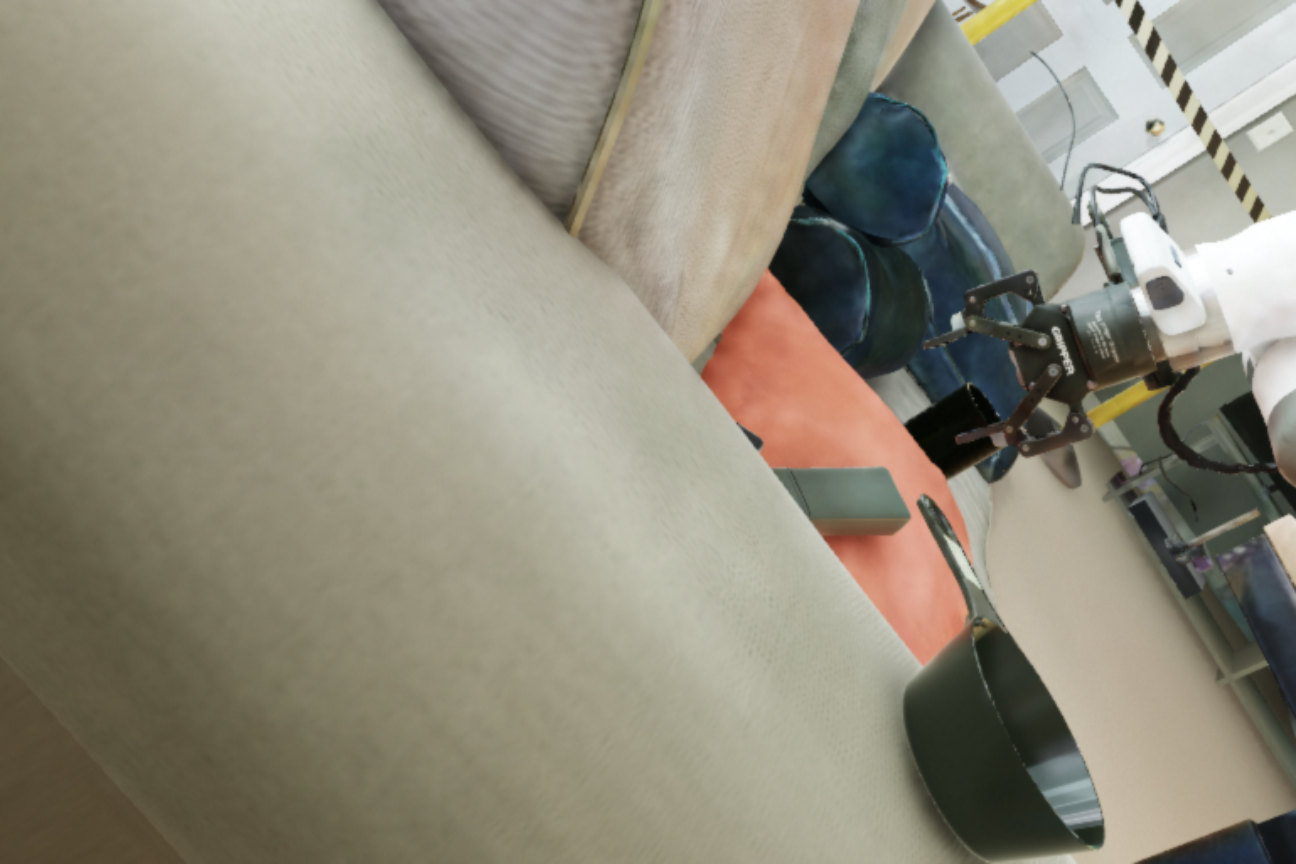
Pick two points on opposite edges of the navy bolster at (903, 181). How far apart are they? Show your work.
Real size ≈ 13.5 cm
Endpoints: (837, 142), (943, 205)
Apparent size = √((943 - 837)² + (205 - 142)²) = 123 px
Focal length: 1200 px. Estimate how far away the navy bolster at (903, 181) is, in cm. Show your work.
Distance from the camera = focal length × real size / apparent size = 1200 × 13.5 / 123 = 131.7 cm
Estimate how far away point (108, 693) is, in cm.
36.4
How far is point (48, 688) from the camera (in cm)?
37.8
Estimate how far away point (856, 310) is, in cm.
119.1
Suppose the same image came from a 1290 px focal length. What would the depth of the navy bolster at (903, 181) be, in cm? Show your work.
Distance from the camera = focal length × real size / apparent size = 1290 × 13.5 / 123 = 141.6 cm
